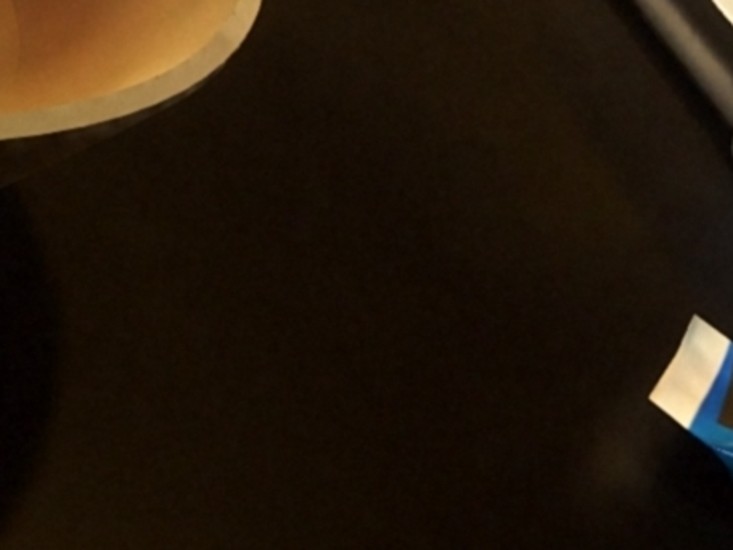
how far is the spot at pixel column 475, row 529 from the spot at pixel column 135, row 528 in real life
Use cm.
5.8 centimeters.
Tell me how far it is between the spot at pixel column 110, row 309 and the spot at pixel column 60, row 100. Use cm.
4.6 centimeters.
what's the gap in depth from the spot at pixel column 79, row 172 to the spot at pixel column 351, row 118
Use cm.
6.4 centimeters.
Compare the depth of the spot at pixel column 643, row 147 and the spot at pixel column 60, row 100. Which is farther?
The spot at pixel column 643, row 147.
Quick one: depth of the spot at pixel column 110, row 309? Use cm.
20.9 centimeters.
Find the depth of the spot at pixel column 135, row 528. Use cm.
17.9 centimeters.
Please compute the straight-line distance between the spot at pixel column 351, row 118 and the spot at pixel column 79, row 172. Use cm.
7.9 centimeters.
